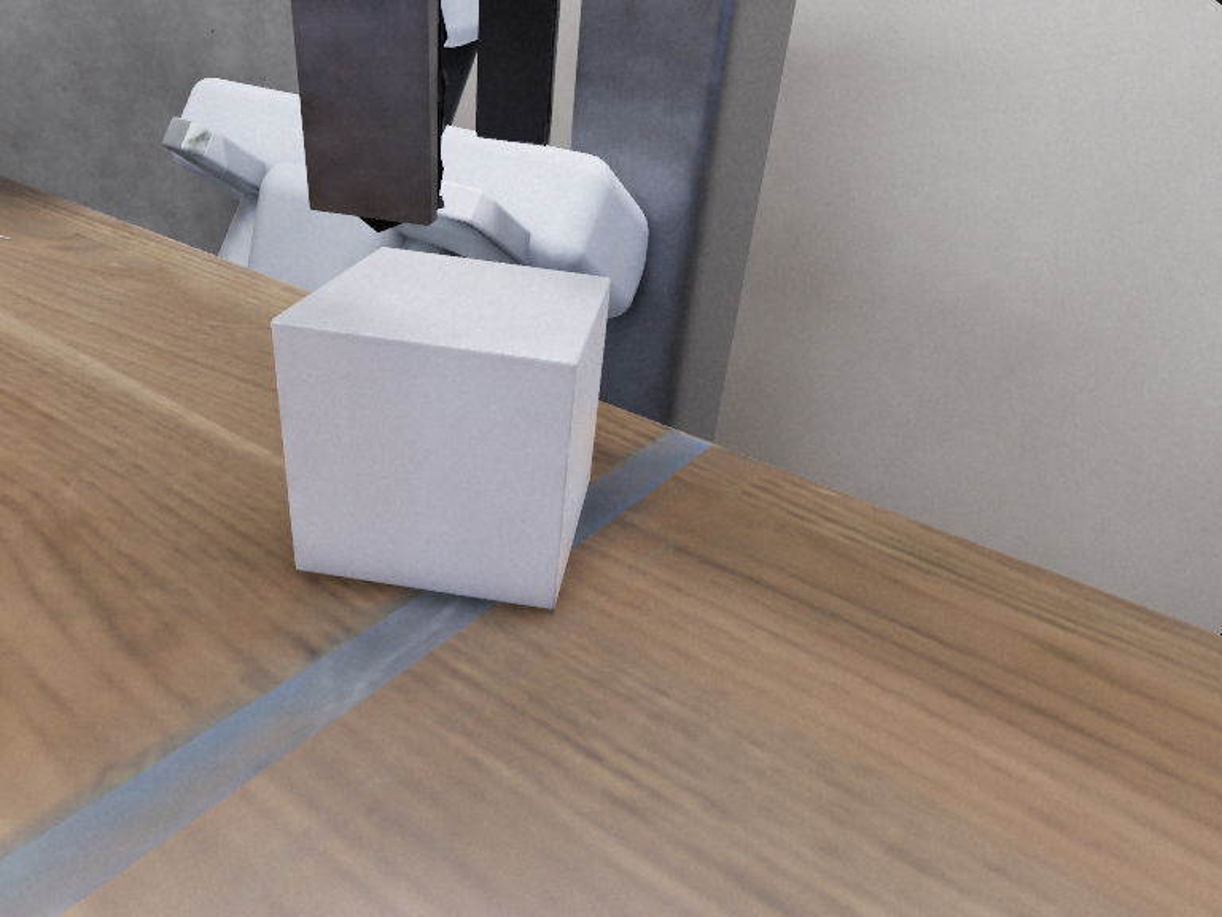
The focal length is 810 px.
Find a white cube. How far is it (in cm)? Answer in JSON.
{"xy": [497, 451], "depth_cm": 17.7}
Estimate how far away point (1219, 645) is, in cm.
21.4
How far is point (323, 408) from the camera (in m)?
0.177
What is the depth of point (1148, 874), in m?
0.150
